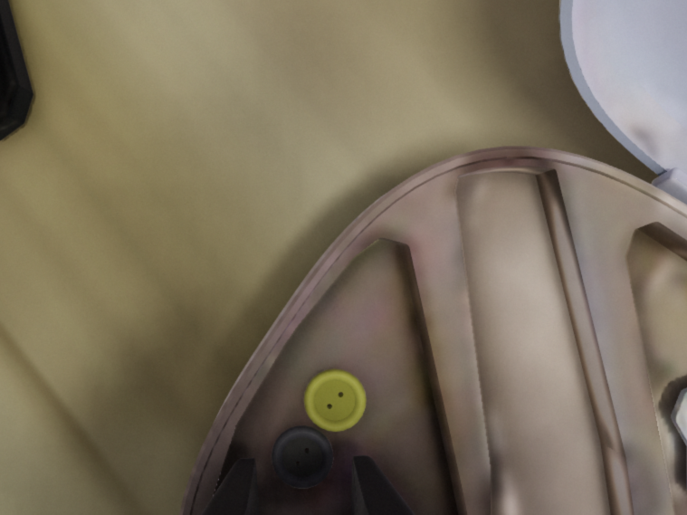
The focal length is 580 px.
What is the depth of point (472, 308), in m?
0.109
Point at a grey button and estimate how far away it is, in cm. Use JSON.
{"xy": [308, 471], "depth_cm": 10.8}
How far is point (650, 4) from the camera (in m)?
0.097
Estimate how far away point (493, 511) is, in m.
0.109
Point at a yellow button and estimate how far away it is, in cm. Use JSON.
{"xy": [348, 402], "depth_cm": 10.7}
